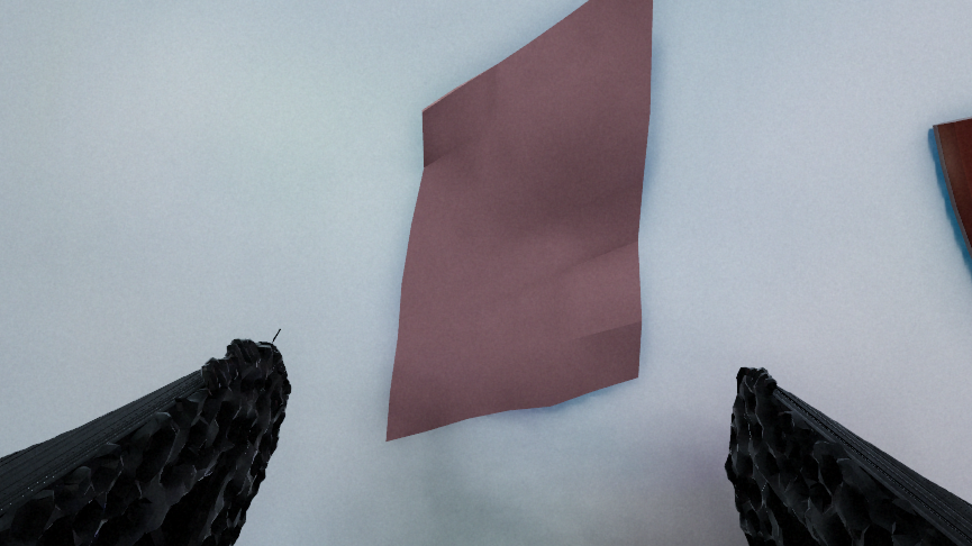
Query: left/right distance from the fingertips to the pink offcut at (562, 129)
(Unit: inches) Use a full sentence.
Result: Lining my fingers up with the pink offcut at (562, 129) takes a sideways move of 0.5 in to the right.
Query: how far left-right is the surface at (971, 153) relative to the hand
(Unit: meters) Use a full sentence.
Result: To line the gripper up with the surface at (971, 153), it needs to move 0.120 m to the right.
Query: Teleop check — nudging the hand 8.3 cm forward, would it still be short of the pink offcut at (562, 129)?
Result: No
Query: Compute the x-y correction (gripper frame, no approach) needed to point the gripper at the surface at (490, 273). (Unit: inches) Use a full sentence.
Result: Move the gripper 0.2 in to the left and 0.4 in down.
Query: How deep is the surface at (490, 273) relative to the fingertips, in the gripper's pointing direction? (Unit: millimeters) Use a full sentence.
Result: Along the gripper's pointing direction, the surface at (490, 273) lies ahead of the fingertips by 53 mm.
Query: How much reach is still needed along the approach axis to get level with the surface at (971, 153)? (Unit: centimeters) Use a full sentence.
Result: For the fingertips to be even with the surface at (971, 153), the arm must advance 6.7 cm.
